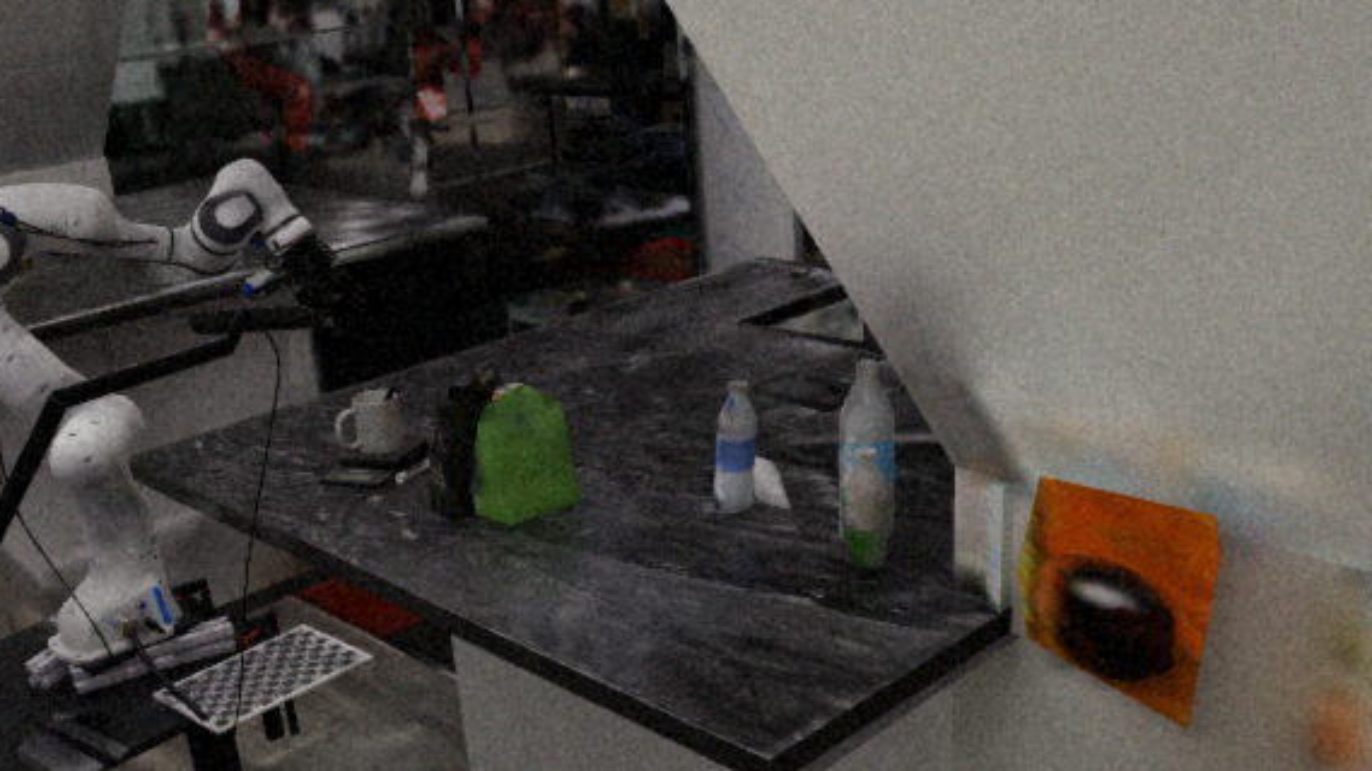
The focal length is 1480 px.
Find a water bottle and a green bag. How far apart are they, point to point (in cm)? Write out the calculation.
Water bottle: at (736, 463), depth ≈ 230.3 cm
Green bag: at (534, 422), depth ≈ 236.4 cm
Difference in the image plane ≈ 32.6 cm
Depth difference = 236.4 - 230.3 = 6.1 cm
Straight-line distance = √(difference in the image plane² + depth difference²) = √(32.6² + 6.1²) = 33.2 cm
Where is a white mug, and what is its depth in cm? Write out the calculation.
Position in the image: (379, 432)
Opposite edges: (335, 422), (400, 422)
Apparent size = 400 - 335 = 65 px
Real size ≈ 11.5 cm
Distance = focal length × real size / apparent size = 1480 × 11.5 / 65 = 261.8 cm
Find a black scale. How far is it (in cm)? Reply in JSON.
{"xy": [374, 475], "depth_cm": 260.1}
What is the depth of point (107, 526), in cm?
240.8
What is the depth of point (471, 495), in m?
2.42
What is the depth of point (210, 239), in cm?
248.3
